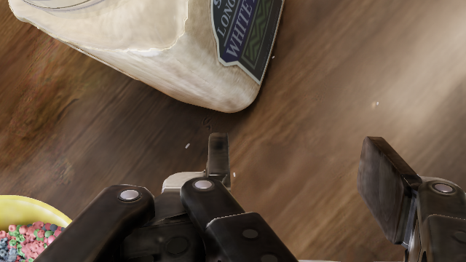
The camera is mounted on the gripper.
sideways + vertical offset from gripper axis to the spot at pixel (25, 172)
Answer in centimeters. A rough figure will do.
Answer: Left by 18 centimeters; down by 9 centimeters
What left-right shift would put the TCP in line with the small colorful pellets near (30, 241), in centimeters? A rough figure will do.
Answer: Left by 15 centimeters
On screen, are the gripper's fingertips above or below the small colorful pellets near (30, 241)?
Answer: Above
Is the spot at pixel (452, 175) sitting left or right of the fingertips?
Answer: Right
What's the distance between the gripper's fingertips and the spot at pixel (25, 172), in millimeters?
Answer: Roughly 260 millimeters
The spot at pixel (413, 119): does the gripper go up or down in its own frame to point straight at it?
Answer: Down
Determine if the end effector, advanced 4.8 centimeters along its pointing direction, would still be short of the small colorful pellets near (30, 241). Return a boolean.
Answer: True
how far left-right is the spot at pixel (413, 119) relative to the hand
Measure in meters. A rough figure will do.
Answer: Right by 0.09 meters
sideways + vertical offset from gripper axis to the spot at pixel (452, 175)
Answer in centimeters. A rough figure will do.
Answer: Right by 10 centimeters; down by 5 centimeters
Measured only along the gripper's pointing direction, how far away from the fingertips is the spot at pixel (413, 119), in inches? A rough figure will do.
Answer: Roughly 4 inches
